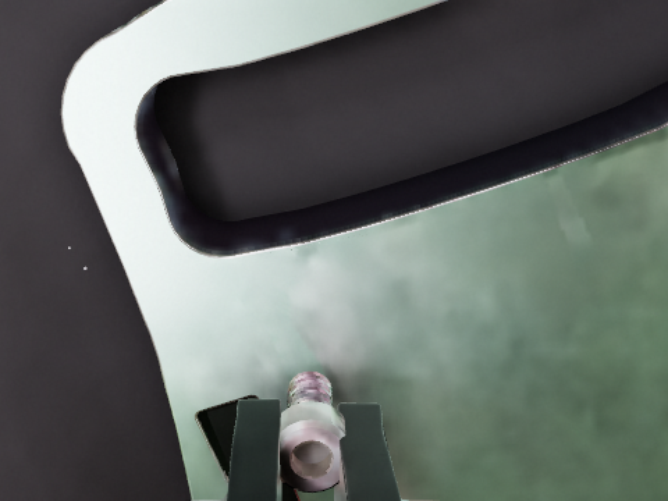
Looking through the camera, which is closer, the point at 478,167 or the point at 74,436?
the point at 478,167

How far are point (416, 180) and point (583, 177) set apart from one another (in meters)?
0.032

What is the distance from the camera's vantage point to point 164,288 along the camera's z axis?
167 mm

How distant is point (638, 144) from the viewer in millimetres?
161

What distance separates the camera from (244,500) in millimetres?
127

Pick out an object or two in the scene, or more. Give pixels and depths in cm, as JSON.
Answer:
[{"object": "bolt", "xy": [306, 436], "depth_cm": 14.4}]

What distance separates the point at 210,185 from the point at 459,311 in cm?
5.3

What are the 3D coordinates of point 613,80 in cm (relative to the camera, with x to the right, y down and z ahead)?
(5.2, -3.2, 17.8)

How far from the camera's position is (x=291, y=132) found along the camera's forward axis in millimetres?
179

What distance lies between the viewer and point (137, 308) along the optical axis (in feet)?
0.624

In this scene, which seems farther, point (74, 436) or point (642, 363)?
point (74, 436)

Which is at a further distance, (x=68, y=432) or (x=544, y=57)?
(x=68, y=432)

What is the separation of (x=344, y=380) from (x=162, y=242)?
42 millimetres

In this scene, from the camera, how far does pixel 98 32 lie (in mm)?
172

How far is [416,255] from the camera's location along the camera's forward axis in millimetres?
166

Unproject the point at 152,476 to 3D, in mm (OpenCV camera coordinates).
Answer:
(-39, 49, 203)

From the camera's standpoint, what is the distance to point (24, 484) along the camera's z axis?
20.3cm

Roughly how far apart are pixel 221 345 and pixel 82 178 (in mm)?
43
